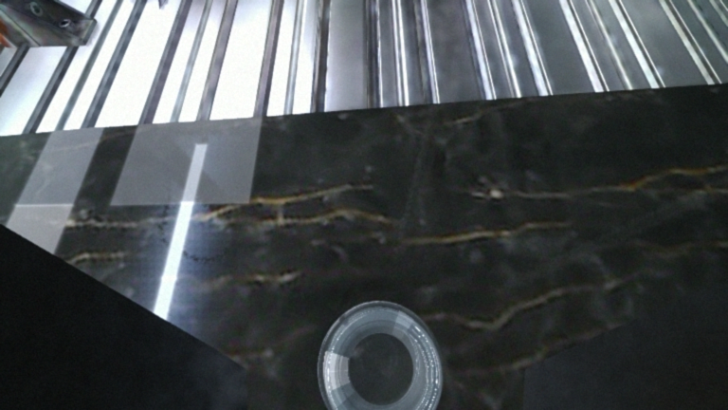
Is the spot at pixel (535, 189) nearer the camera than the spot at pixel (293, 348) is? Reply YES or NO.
NO.
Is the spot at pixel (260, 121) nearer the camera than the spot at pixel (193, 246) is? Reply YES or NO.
NO.
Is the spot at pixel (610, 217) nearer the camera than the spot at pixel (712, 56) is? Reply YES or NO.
YES.
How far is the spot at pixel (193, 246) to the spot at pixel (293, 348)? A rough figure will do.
8cm.
